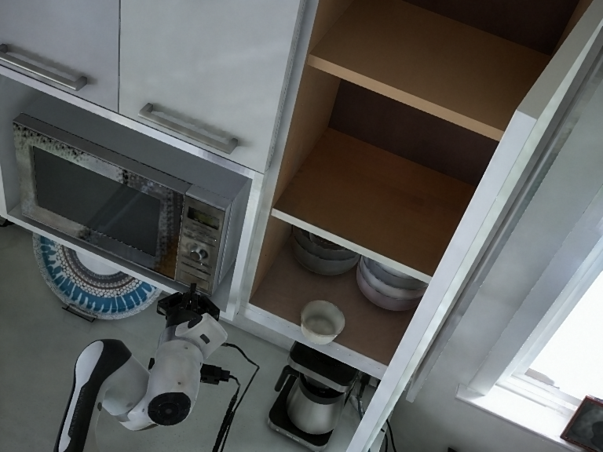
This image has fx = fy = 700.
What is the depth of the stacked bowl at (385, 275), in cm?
147.5
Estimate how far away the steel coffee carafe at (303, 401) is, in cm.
187.0
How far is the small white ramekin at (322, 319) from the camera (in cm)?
148.0
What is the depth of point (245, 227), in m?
1.30
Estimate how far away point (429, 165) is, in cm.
148.2
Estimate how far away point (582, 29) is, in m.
0.69
